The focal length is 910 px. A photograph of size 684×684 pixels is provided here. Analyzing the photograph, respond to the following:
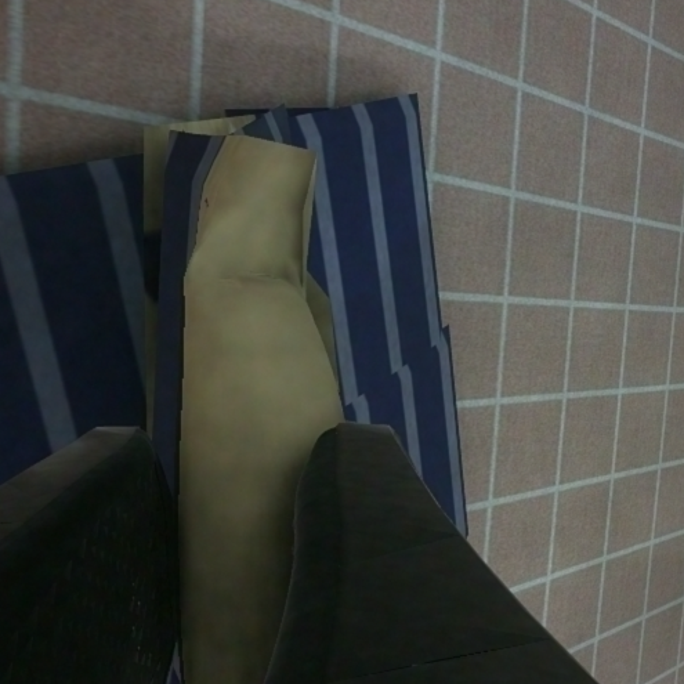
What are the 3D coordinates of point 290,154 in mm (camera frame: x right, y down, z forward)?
(-5, -18, 88)

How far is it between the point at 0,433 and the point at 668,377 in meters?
0.336

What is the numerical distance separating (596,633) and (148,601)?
0.387m

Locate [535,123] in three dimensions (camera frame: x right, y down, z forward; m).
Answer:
(0.073, -0.083, 0.345)

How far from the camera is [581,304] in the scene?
0.378 meters

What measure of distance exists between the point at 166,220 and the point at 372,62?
17.0 cm

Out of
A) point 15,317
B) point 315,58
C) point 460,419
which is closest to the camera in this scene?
point 15,317

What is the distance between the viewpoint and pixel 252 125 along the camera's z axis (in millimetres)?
187

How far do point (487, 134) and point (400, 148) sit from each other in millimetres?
70

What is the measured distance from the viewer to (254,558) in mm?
63

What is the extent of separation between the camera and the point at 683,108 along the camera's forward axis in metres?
0.426

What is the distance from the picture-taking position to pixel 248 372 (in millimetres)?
68

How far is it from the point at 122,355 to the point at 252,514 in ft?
0.535

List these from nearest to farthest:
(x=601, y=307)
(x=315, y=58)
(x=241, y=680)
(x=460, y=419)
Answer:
(x=241, y=680) → (x=315, y=58) → (x=460, y=419) → (x=601, y=307)

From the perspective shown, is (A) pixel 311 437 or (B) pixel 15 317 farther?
(B) pixel 15 317

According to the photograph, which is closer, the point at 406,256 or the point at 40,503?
the point at 40,503

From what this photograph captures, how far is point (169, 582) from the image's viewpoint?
77mm

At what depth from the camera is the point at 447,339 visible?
29.8 centimetres

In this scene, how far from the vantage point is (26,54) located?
20.8 centimetres

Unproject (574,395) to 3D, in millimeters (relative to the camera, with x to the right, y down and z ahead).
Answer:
(99, 23, 380)

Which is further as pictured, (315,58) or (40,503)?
(315,58)

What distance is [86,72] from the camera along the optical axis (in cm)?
21.8
